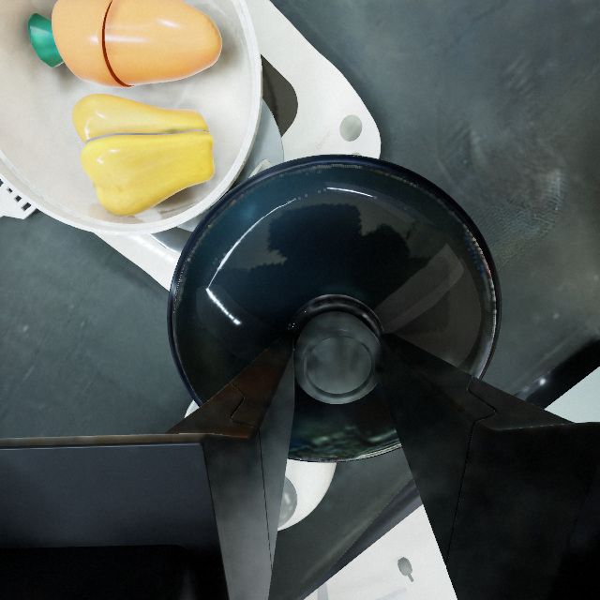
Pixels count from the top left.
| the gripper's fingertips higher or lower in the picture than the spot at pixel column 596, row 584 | higher |
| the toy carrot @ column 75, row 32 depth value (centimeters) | 14.4 |
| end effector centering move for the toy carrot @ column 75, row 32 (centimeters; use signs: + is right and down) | [-9.9, -10.2] |
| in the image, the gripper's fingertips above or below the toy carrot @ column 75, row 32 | below |
